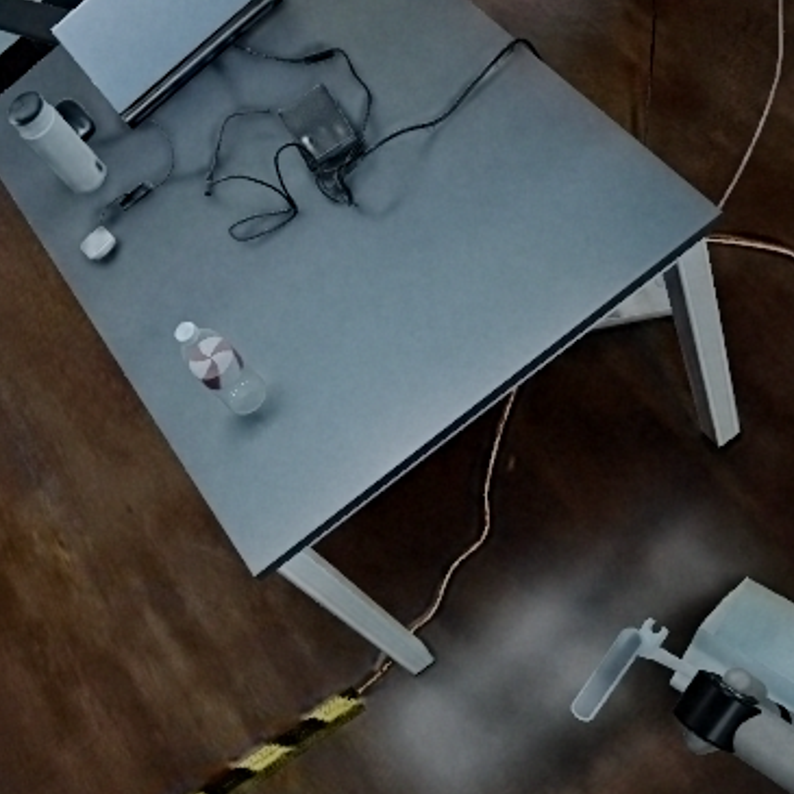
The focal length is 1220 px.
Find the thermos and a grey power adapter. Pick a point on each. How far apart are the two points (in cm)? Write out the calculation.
Thermos: pixel (68, 162), depth ≈ 212.8 cm
Grey power adapter: pixel (316, 118), depth ≈ 200.5 cm
Offset across the image ≈ 42.6 cm
Depth offset = 212.8 − 200.5 = 12.3 cm
Distance = √(offset across the image² + depth offset²) = √(42.6² + 12.3²) = 44.3 cm
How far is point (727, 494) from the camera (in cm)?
228.3
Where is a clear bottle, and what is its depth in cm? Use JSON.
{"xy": [227, 383], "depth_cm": 177.9}
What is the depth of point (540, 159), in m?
1.82
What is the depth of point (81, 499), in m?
2.94
